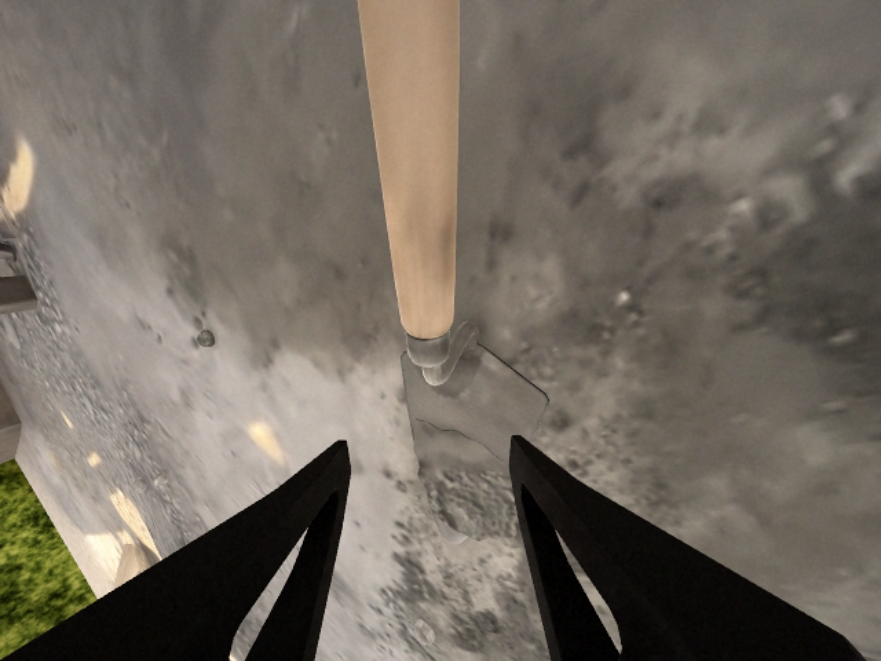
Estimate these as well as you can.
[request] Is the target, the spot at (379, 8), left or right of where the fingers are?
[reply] left
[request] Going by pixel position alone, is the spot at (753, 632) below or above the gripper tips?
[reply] below
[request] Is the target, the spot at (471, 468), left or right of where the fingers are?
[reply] right
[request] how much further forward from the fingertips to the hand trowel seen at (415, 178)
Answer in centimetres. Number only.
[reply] 4.1
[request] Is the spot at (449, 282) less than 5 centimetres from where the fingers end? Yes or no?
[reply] no
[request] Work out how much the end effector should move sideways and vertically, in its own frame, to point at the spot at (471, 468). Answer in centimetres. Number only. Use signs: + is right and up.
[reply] (3.0, -11.3)
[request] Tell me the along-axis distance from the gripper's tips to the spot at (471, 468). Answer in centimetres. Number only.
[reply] 10.4
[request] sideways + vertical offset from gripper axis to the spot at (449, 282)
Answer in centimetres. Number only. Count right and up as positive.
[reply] (0.9, 4.4)
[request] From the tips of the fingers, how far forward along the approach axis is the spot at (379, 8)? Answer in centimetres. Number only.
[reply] 3.6
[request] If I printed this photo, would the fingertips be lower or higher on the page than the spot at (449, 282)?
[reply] lower
